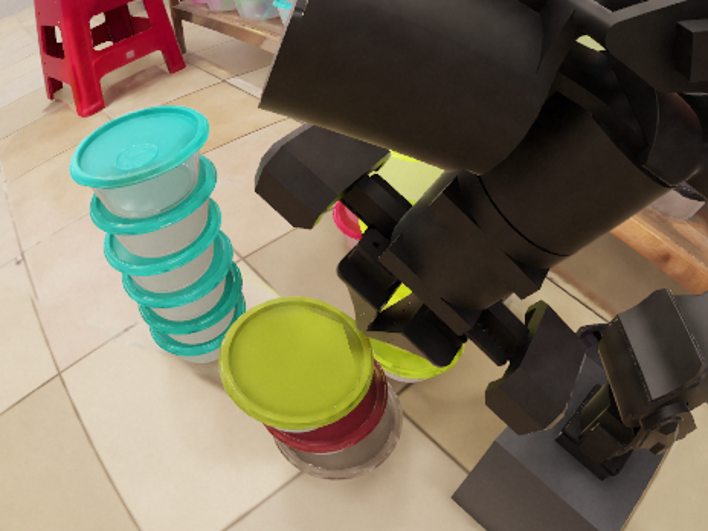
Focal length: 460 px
[request] Who is nearer to the camera, the spot at pixel (89, 142) or the red plastic stool at (72, 58)?
[reply] the spot at pixel (89, 142)
[request] How much is the distance from the red plastic stool at (72, 58) to the spot at pixel (89, 142)? A rough figure will do. Write numbers in words.
[reply] ninety-nine centimetres
[request] The spot at pixel (170, 305) is how far from the camera? A rough figure will do. Write numbers in words.
[reply] forty-eight centimetres
[request] The spot at pixel (199, 182) is further than the spot at pixel (482, 276) by how much? A rough figure will do. Write numbers in words.
[reply] twenty-nine centimetres
[request] What distance is there between the spot at pixel (92, 57) and the spot at pixel (170, 305)? A rough figure will do. Write numbers in words.
[reply] one hundred eight centimetres
[request] What margin of depth does the spot at pixel (92, 57) have over the spot at pixel (508, 45)? A rough figure will do. Write numbers in words.
[reply] one hundred two centimetres
[request] Please report the distance between the lens and the spot at pixel (679, 363). A rough figure will do. Write numbers in words.
[reply] twenty-two centimetres
